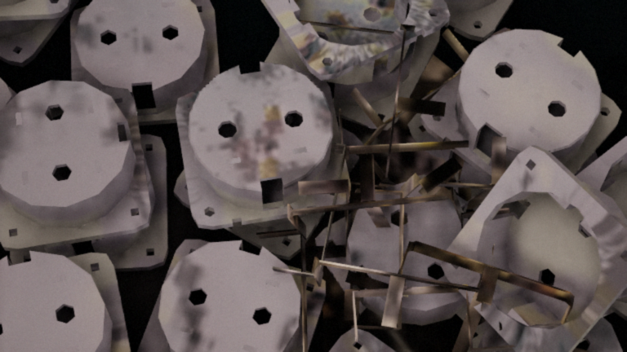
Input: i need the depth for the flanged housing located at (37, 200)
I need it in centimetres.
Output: 35.6 centimetres
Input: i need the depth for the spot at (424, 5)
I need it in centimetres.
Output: 38.3 centimetres
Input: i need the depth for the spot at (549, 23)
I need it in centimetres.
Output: 42.6 centimetres
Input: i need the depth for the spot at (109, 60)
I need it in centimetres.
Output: 39.6 centimetres
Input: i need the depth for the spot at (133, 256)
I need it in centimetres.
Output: 38.6 centimetres
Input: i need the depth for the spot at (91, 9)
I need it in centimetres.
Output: 40.4 centimetres
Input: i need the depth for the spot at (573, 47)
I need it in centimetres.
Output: 42.2 centimetres
